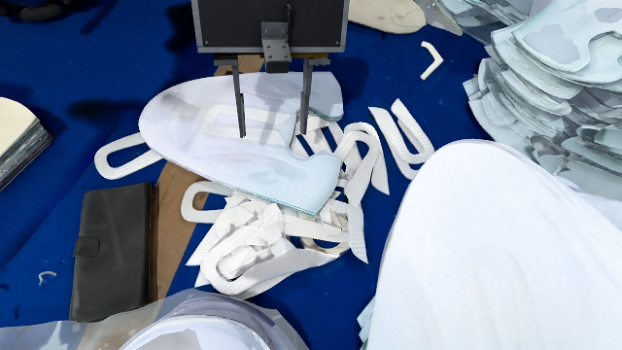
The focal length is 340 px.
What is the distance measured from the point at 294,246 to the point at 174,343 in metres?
0.196

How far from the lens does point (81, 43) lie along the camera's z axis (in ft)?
2.025

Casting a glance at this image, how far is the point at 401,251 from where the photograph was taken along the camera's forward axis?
337 mm

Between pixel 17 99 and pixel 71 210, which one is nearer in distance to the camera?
pixel 71 210

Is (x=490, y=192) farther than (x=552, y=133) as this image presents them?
No

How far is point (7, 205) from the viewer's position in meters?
0.453

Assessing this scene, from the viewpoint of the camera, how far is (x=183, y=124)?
52.5cm

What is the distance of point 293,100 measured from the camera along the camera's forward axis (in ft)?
1.889

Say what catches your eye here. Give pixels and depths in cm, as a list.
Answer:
- black phone wallet (103, 261): 41.2 cm

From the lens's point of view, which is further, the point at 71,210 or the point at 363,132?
the point at 363,132

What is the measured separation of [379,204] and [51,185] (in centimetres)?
46.3

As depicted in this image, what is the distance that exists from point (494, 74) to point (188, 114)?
0.495 m

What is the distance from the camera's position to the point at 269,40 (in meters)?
0.362

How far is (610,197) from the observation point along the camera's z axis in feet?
1.473

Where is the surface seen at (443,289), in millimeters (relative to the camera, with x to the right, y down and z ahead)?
(127, 109, 328)

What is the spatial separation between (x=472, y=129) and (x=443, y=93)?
3.57 inches

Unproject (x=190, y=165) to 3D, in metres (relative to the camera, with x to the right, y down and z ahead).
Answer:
(-0.170, -0.013, 0.485)

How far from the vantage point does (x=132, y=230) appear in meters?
0.431
